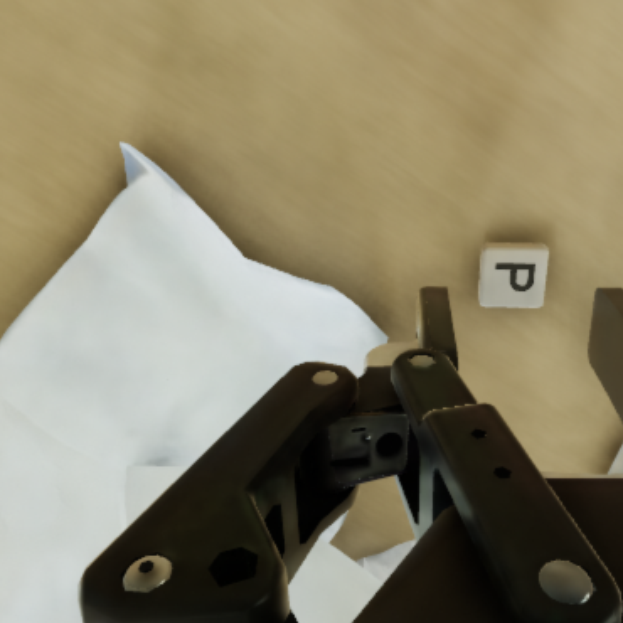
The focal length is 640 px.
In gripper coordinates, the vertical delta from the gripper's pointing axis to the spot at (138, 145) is 4 cm up.
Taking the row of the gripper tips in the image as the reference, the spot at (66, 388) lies below it.
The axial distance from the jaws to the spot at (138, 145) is 2 cm.
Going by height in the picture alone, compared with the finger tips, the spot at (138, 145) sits higher.
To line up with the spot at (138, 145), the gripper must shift left.
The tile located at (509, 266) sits 2 cm from the gripper's fingertips.
